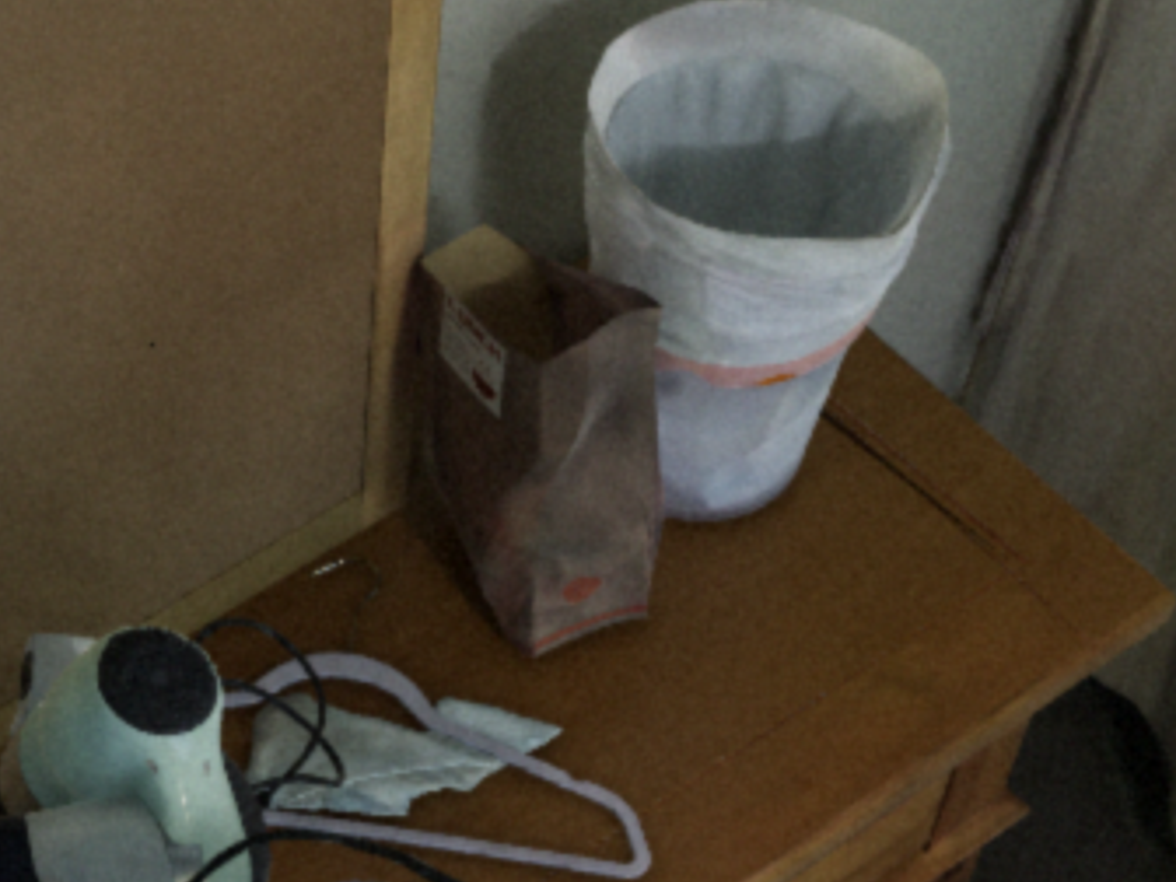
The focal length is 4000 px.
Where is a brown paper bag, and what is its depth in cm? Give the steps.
Position in the image: (516, 334)
Endpoints: (539, 256), (546, 650)
Span in pixels = √((546 - 539)² + (650 - 256)²) = 394 px
Physical span ≈ 27.4 cm
Depth = focal length × physical span / span in pixels = 4000 × 27.4 / 394 = 278.2 cm
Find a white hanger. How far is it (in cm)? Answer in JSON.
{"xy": [376, 677], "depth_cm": 276.9}
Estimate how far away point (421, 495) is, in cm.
288.3
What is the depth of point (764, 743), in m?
2.76
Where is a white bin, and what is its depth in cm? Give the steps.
Position in the image: (722, 162)
Endpoints: (592, 259), (906, 259)
Span in pixels = 906 - 592 = 314 px
Physical span ≈ 21.0 cm
Depth = focal length × physical span / span in pixels = 4000 × 21.0 / 314 = 267.5 cm
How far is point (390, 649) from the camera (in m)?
2.80
